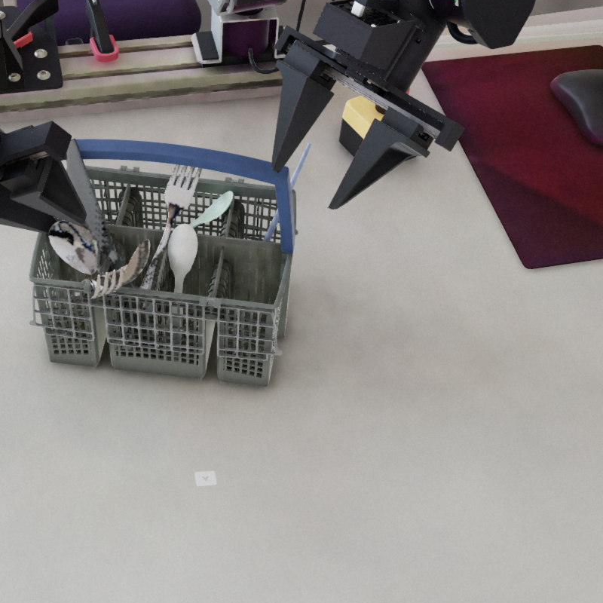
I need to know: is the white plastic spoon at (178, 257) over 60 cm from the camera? Yes
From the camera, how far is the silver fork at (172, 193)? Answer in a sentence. The distance from the camera to the silver fork at (172, 193) is 101.0 cm.
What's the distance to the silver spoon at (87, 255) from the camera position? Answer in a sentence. The silver spoon at (87, 255) is at a depth of 91.8 cm.
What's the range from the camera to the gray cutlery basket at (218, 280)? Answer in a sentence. The gray cutlery basket at (218, 280) lies at roughly 100.7 cm from the camera.
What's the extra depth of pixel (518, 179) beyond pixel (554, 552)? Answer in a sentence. Pixel (518, 179) is farther from the camera than pixel (554, 552) by 29.9 cm.
